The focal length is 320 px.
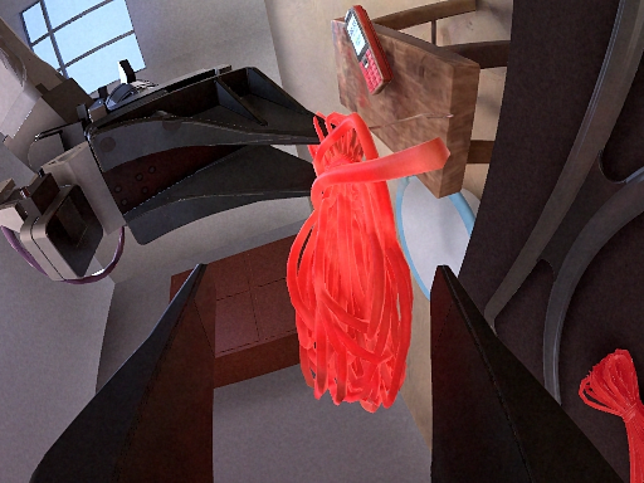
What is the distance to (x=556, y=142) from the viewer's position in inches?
5.37

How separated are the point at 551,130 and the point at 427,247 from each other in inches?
33.92

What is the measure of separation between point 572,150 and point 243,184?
0.570ft

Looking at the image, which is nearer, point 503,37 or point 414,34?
point 503,37

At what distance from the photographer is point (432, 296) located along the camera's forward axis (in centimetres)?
8.8

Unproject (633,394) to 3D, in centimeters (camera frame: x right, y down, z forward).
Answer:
(16.6, 8.1, 9.8)

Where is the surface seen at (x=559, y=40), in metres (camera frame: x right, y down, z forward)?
(0.117, -0.099, 0.105)

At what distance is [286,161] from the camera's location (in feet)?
0.586

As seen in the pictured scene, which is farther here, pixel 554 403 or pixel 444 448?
pixel 444 448

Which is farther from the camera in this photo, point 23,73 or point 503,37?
point 503,37

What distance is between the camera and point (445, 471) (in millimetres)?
67

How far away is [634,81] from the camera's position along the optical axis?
0.076 metres

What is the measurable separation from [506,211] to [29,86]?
0.365 meters

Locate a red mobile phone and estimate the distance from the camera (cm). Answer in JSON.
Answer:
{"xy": [371, 50], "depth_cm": 34.8}

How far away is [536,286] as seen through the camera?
18.8cm

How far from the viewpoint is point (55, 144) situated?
169 mm

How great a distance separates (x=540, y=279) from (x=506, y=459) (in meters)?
0.182

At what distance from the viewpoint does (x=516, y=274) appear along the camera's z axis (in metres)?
0.199
